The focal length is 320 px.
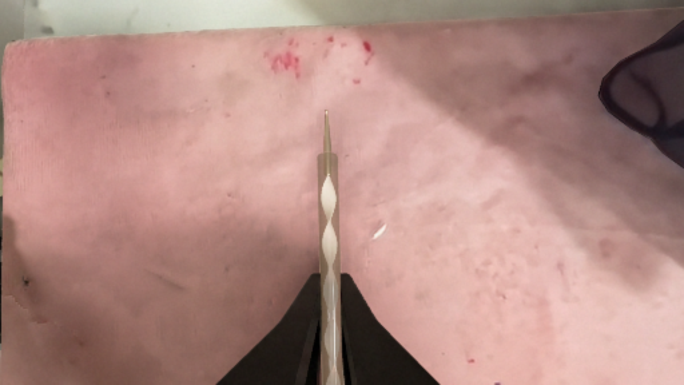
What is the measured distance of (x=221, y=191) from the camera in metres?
0.126

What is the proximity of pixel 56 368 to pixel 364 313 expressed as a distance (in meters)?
0.123

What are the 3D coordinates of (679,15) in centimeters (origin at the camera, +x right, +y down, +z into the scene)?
(13.8, -7.2, 13.1)

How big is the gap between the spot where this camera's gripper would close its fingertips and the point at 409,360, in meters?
0.055

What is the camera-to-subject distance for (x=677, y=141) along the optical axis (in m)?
0.084

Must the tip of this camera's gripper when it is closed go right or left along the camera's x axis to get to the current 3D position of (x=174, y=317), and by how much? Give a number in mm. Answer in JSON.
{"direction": "left", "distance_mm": 59}

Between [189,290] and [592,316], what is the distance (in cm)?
15.4

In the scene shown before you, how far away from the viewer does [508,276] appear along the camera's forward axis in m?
0.123

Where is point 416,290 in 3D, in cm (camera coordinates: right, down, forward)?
(2.8, 3.7, 12.3)

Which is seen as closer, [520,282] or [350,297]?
[350,297]

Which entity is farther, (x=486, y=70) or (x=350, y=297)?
(x=486, y=70)

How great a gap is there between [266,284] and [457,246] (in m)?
0.075

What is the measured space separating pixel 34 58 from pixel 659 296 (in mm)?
262

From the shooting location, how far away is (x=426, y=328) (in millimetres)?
122

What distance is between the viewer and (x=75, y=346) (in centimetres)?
12.0

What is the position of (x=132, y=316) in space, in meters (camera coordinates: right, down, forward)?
(-0.079, 0.047, 0.121)

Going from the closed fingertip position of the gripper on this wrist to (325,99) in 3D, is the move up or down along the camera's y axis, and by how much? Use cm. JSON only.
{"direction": "up", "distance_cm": 7.1}

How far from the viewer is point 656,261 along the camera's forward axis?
0.124m

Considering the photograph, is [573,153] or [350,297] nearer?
[350,297]

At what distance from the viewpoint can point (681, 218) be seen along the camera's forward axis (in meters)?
0.126

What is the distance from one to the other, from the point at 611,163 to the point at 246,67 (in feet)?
0.492

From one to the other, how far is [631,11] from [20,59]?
24.8cm

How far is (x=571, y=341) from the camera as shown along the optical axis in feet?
0.398

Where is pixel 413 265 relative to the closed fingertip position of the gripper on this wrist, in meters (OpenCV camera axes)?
(0.031, -0.005, 0.009)

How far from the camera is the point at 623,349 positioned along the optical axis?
12.1cm
